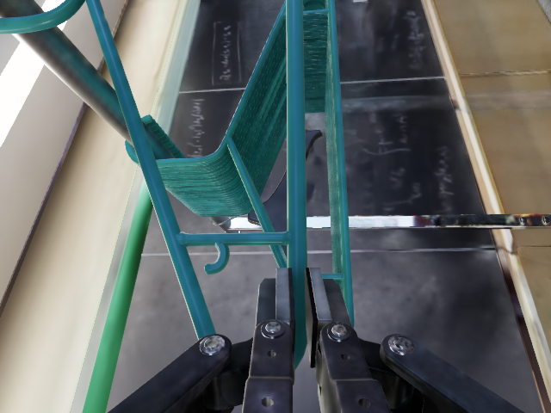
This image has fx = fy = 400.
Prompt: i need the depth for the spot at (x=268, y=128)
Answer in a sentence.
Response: The camera's distance to the spot at (x=268, y=128) comes out to 21.8 inches.

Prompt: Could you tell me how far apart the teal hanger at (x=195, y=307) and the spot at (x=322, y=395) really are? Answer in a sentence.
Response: distance from the teal hanger at (x=195, y=307) to the spot at (x=322, y=395) is roughly 2.7 inches

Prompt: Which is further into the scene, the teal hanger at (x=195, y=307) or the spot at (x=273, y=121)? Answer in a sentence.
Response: Out of the teal hanger at (x=195, y=307) and the spot at (x=273, y=121), the one further from the camera is the spot at (x=273, y=121).

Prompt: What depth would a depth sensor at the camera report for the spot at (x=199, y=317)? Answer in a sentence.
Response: In this image, the depth of the spot at (x=199, y=317) is roughly 6.7 inches.

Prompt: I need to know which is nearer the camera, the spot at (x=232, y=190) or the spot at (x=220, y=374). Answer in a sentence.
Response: In the comparison between the spot at (x=232, y=190) and the spot at (x=220, y=374), the closer to the camera is the spot at (x=220, y=374).

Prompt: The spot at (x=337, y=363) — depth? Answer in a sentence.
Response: From the lens, the spot at (x=337, y=363) is about 4.6 inches away.

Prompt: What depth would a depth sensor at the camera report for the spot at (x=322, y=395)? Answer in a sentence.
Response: From where the picture was taken, the spot at (x=322, y=395) is about 4.9 inches away.

